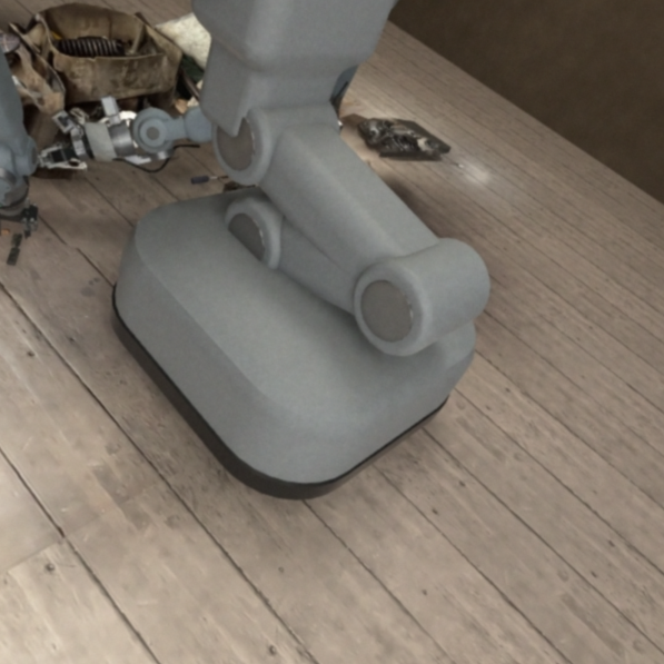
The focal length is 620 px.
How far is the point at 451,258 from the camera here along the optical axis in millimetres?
986

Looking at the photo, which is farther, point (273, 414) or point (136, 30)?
point (136, 30)

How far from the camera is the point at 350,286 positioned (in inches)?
39.80

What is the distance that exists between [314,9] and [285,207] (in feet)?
0.999

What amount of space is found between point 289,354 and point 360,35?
0.542 m

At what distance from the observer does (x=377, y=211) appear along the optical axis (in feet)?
3.301

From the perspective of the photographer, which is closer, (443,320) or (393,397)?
(443,320)

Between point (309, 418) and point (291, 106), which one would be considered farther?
point (291, 106)

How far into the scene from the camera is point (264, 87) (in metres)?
1.001

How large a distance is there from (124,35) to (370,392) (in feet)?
5.009

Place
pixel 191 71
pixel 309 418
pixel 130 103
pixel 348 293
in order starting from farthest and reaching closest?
pixel 191 71
pixel 130 103
pixel 348 293
pixel 309 418

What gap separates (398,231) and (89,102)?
114.2cm

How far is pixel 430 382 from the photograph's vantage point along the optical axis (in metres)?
1.098

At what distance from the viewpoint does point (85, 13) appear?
5.943ft

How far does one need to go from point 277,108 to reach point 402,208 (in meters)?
0.269

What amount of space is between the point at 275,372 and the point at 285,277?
226 mm

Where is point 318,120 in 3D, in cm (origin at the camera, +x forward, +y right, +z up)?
(110.5, -2.4, 37.6)

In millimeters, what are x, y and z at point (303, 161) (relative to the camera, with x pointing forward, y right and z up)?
(1021, -47, 279)

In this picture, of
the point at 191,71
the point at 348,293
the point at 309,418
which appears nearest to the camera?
the point at 309,418

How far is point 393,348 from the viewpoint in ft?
3.194

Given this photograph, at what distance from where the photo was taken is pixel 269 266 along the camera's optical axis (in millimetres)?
1115

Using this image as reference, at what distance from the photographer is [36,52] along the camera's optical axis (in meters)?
1.601

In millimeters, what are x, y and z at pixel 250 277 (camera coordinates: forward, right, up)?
(1080, -141, 95)
